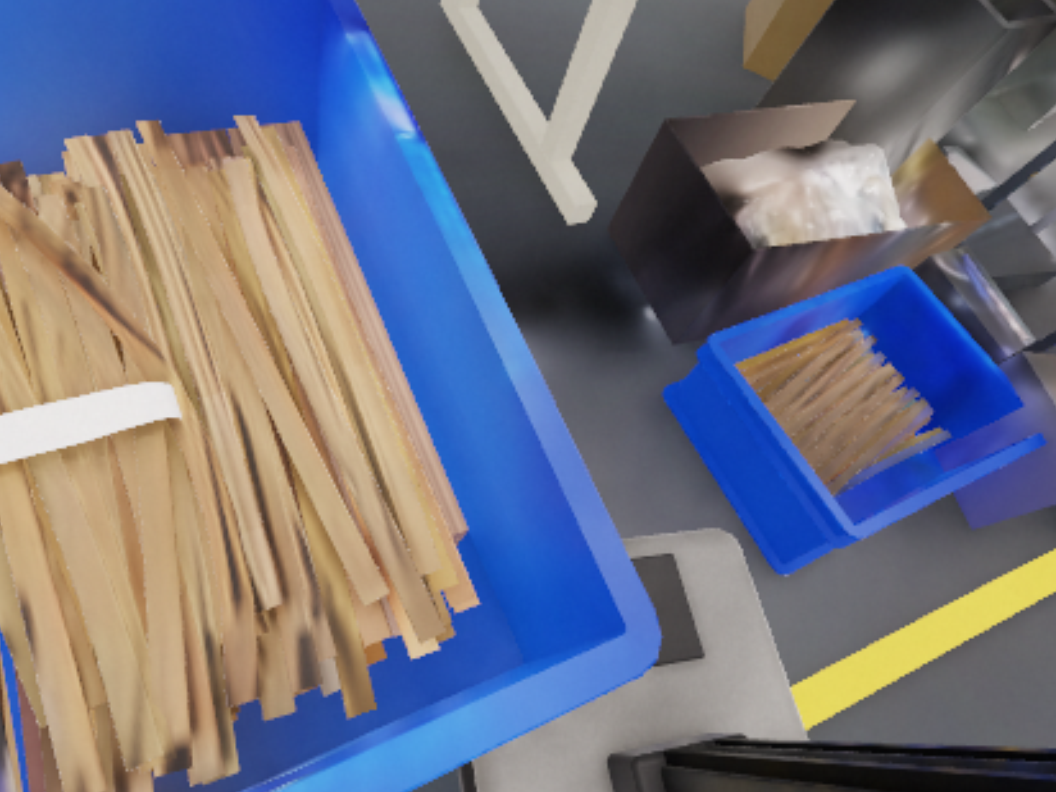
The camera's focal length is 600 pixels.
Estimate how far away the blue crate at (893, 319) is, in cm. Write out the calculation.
Real size ≈ 60.1 cm
Edges: (712, 475), (973, 340)
Size in pixels = sqrt((973 - 712)^2 + (475 - 340)^2) = 294 px
Distance = focal length * real size / size in pixels = 600 * 60.1 / 294 = 122.7 cm
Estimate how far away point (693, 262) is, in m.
1.220
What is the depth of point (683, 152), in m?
1.175
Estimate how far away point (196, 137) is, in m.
0.523
